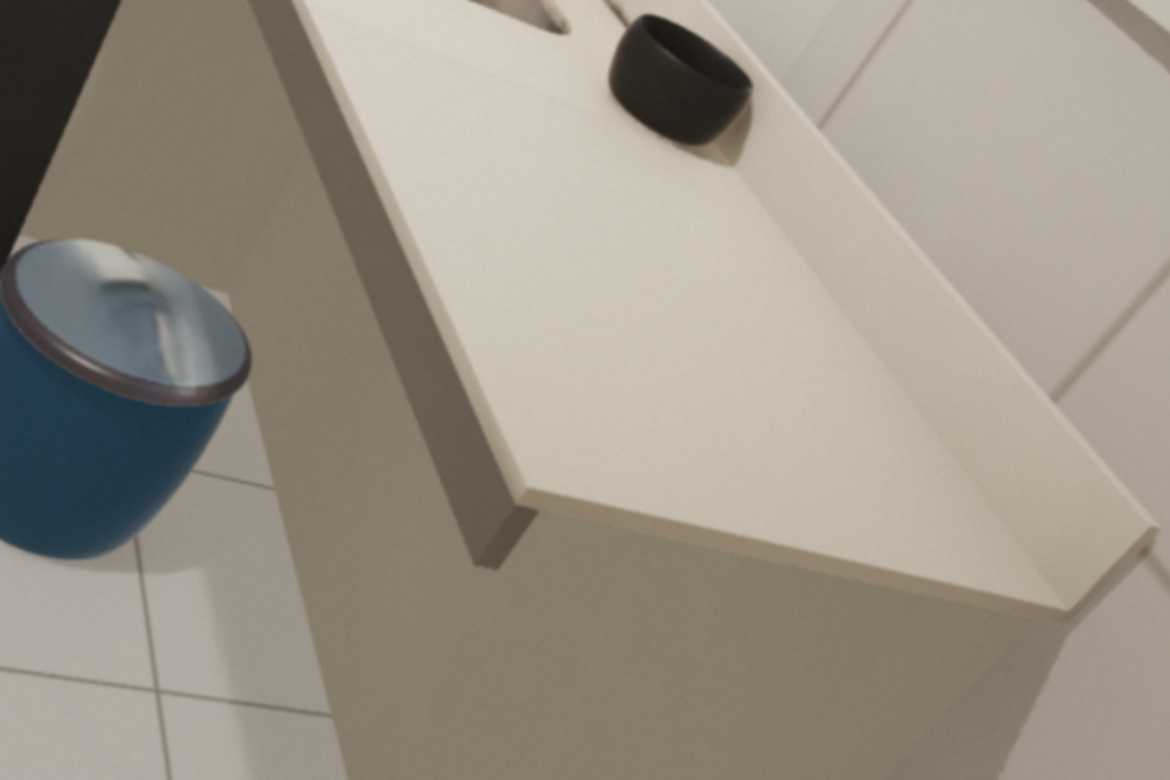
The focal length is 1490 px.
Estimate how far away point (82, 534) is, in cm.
201.4
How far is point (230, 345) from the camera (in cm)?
204.3
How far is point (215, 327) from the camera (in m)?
2.053
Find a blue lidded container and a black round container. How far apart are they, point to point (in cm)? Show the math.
Blue lidded container: pixel (82, 487), depth ~ 194.9 cm
Black round container: pixel (678, 71), depth ~ 167.4 cm
Gap in the image plane ~ 90.0 cm
Depth gap = 194.9 - 167.4 = 27.5 cm
Total distance = sqrt(gap in the image plane**2 + depth gap**2) = sqrt(90.0**2 + 27.5**2) = 94.1 cm
